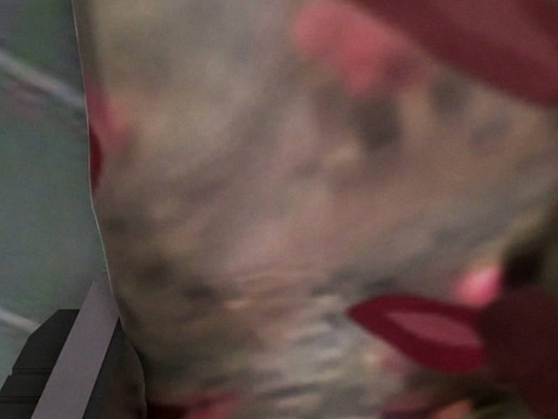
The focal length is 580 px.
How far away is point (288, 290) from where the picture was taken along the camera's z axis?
0.06m

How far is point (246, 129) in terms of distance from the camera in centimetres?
5.0

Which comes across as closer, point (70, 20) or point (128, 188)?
point (128, 188)

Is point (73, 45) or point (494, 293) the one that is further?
point (73, 45)

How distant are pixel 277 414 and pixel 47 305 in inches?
2.18

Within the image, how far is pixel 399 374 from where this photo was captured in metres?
0.07

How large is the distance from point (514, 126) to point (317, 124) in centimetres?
1.7

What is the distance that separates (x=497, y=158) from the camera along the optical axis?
0.05 meters

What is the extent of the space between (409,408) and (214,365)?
0.02 m

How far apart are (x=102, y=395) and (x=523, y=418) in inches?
1.99

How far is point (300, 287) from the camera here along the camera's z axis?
60mm

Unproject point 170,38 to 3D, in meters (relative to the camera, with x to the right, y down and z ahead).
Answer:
(-0.009, -0.014, 0.047)

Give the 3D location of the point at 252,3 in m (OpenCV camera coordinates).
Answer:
(-0.002, -0.016, 0.045)

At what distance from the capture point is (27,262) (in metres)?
0.10

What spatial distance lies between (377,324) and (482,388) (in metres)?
0.02

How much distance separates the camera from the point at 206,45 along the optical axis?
0.05 meters

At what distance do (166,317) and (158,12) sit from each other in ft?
0.10

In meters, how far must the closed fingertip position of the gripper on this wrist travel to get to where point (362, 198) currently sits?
0.04

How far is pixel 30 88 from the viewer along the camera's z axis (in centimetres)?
8.6

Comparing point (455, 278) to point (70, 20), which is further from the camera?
point (70, 20)

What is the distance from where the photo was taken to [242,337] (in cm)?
6.6

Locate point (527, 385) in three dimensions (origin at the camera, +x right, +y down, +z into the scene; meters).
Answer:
(0.029, 0.021, 0.068)

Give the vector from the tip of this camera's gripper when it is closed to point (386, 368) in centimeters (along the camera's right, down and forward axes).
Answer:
(-0.5, 0.3, -1.9)
